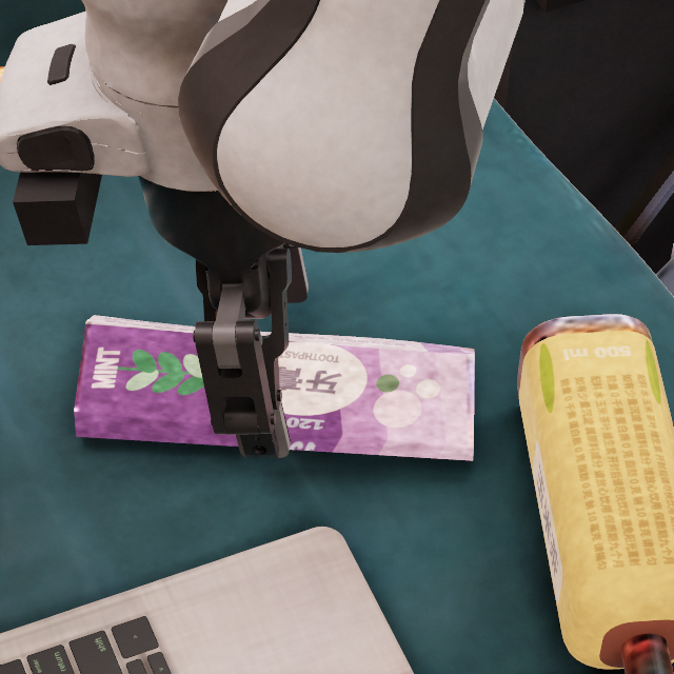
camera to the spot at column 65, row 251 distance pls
About 106.1 centimetres
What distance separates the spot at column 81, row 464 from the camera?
About 97.5 centimetres
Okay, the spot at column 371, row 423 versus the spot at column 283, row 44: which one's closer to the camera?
The spot at column 283, row 44
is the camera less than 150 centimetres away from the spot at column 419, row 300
Yes
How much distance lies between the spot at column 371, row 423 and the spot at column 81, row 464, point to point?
About 13.3 centimetres
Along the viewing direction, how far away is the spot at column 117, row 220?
About 107.4 centimetres
